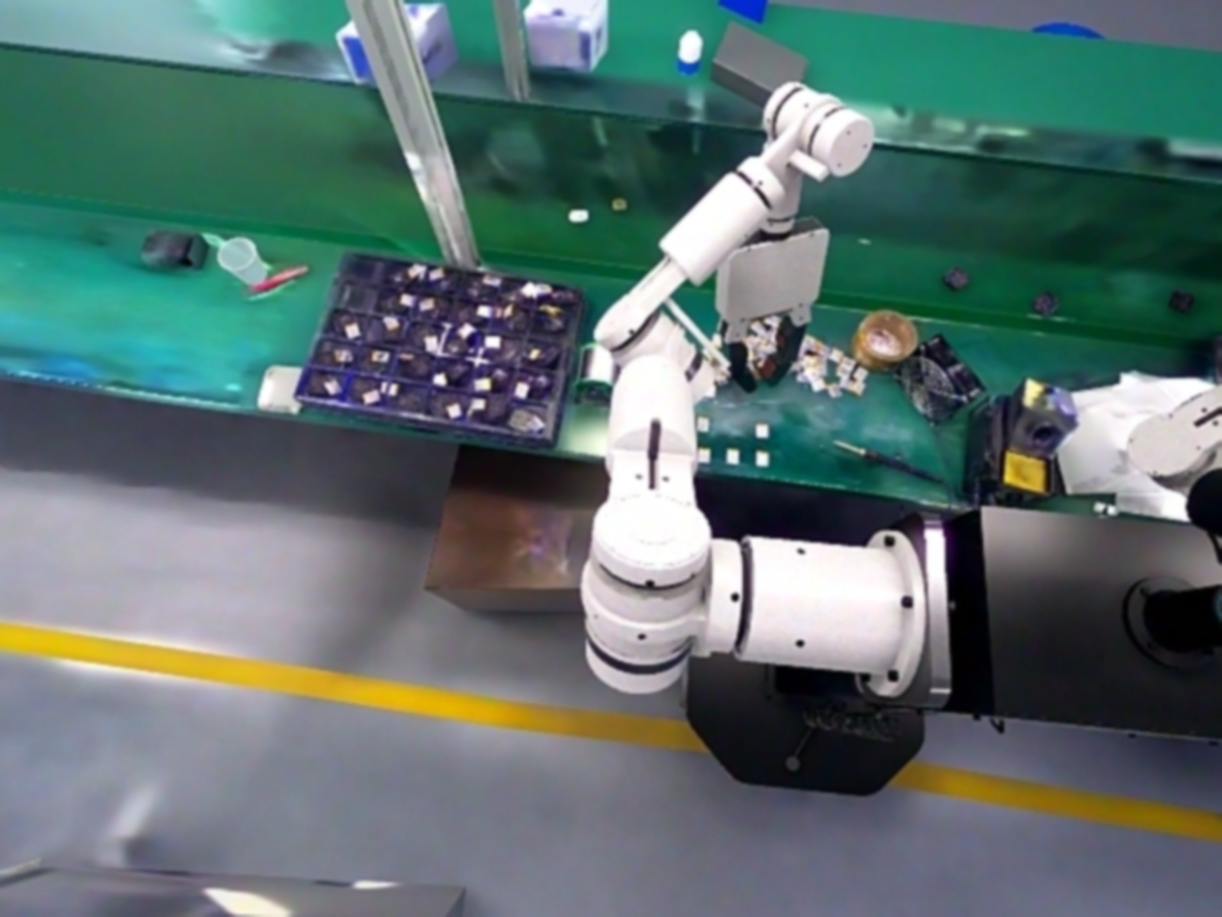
What is the longest dimension of the black tray at x=358, y=270 in feet? Answer: About 1.5 ft
The black tray at x=358, y=270 — how wide is it in reality in feet? Answer: About 1.0 ft
What distance separates the black tray at x=358, y=270 from the camera in feet? Answer: About 4.1 ft
